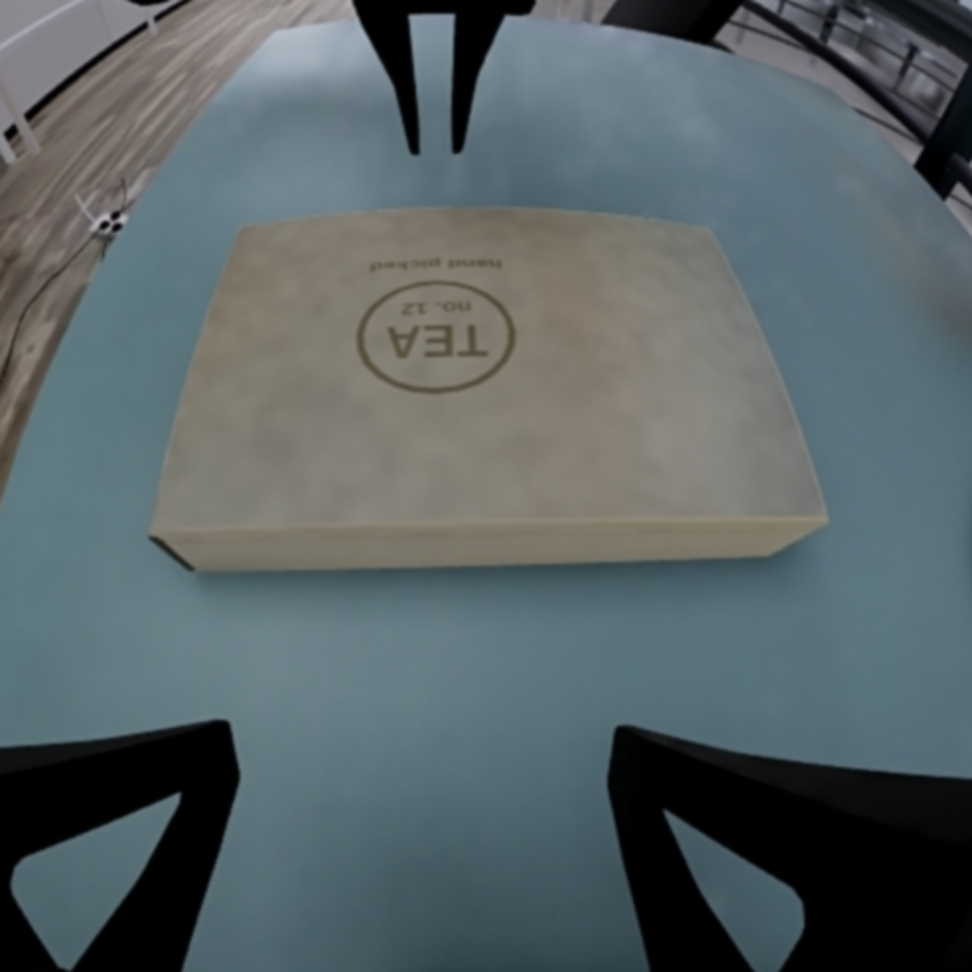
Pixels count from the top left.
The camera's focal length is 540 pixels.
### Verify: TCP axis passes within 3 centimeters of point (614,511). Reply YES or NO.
NO

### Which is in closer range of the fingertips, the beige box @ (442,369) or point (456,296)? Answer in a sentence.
Relative to the fingertips, the closer of the beige box @ (442,369) and point (456,296) is the beige box @ (442,369).

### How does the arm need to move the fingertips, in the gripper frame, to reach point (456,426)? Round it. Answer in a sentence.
The TCP reaches point (456,426) after a tool-frame translation of 1 centimeter to the right, 6 centimeters up and 8 centimeters forward.

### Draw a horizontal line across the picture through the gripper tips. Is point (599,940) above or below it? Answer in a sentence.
Point (599,940) appears below the gripper tips in the picture.

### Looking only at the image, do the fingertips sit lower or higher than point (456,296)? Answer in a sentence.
In the image, the fingertips appear lower than point (456,296).

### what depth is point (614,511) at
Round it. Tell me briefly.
The range from the camera to point (614,511) is 15 centimeters.

